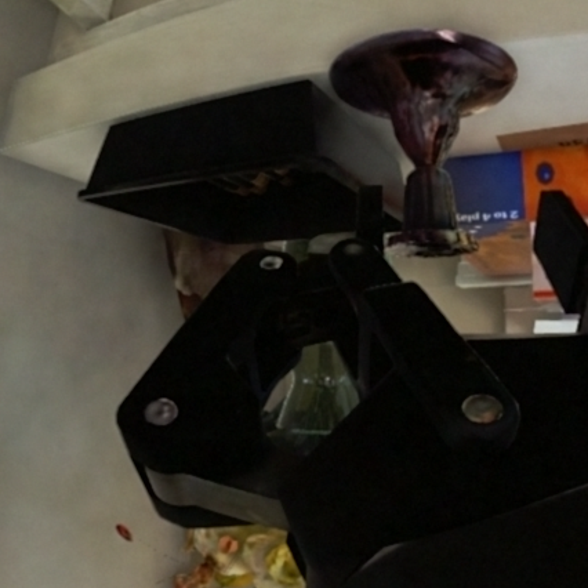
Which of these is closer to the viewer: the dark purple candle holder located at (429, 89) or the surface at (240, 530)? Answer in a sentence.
The closer one is the dark purple candle holder located at (429, 89).
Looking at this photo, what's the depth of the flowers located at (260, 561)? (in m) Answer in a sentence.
That's 0.482 m.
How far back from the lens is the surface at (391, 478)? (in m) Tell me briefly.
About 0.076 m from the camera.
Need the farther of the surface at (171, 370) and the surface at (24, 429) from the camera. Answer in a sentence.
The surface at (24, 429) is the farther one.
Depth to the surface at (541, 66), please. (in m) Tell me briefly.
Looks like 0.233 m.
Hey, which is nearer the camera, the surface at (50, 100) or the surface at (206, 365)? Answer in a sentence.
It's the surface at (206, 365).
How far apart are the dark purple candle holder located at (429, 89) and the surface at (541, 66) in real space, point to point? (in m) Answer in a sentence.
They're about 0.058 m apart.
